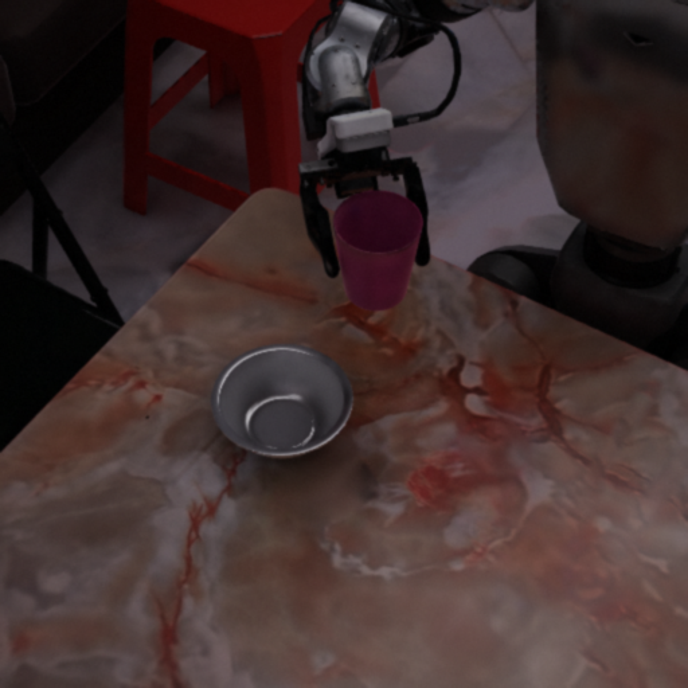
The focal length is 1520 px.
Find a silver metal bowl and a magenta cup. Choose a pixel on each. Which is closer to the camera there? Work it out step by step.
Silver metal bowl: pixel (286, 389), depth ~ 140.9 cm
Magenta cup: pixel (378, 265), depth ~ 125.2 cm
Comparison: 125.2 < 140.9
Closer: magenta cup
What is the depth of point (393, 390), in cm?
141.7
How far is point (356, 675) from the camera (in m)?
1.23
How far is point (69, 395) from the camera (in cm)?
141.0
